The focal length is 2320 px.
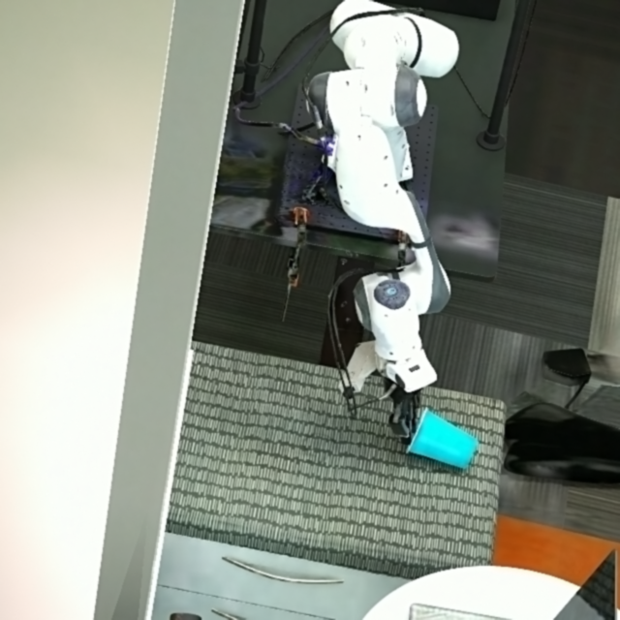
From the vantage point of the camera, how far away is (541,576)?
13.486 feet

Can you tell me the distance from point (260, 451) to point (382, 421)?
264 millimetres

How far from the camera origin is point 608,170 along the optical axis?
620.4cm

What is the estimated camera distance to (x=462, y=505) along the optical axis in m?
4.409

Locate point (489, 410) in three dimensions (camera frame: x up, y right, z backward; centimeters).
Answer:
(-19.9, 35.7, -461.4)

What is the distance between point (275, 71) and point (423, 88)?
2.900ft

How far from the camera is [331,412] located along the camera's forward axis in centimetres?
454.5

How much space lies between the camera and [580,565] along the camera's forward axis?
5.148m

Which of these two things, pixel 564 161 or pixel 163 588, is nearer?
pixel 163 588

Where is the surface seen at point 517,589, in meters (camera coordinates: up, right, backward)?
(-0.491, 0.365, -4.082)

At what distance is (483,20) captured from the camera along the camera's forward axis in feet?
17.330

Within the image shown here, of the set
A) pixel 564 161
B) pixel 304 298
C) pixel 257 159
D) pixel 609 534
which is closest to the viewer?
pixel 257 159

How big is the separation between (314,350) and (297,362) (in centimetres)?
89.2

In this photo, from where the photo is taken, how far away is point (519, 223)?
19.637ft

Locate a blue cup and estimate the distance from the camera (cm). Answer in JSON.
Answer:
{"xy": [427, 440], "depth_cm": 443.4}

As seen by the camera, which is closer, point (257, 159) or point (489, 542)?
point (489, 542)

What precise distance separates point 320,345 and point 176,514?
51.50 inches

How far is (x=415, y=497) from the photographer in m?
4.406
